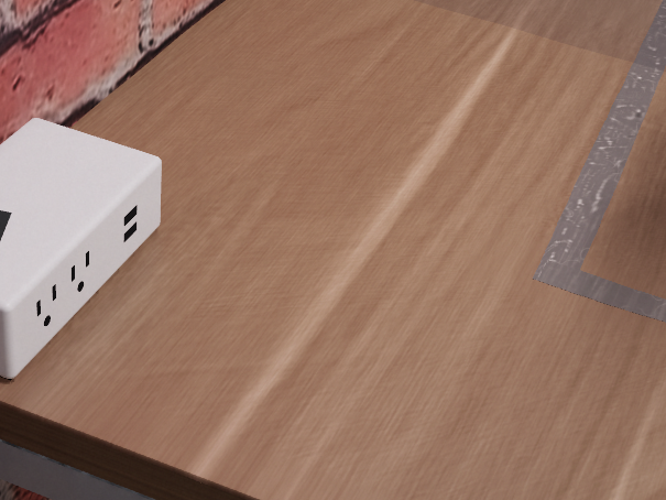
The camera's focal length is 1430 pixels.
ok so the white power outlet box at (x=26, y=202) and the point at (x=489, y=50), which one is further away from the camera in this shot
point at (x=489, y=50)
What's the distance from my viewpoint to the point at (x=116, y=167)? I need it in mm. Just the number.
707
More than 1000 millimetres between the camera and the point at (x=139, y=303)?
No.
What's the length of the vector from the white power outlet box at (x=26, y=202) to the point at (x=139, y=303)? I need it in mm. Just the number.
72
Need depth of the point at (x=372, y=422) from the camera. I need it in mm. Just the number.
643
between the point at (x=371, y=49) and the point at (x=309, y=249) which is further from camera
point at (x=371, y=49)
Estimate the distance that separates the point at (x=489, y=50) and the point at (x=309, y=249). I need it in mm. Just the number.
261
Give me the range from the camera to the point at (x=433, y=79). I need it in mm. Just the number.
899
